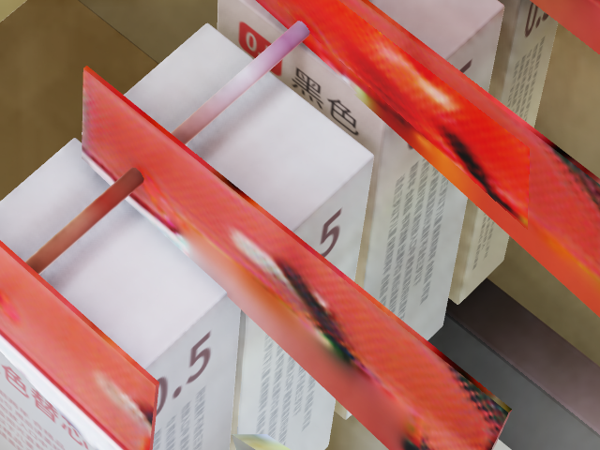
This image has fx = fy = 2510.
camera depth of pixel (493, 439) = 19 inches
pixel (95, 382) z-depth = 19 inches
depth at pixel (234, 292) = 21 inches
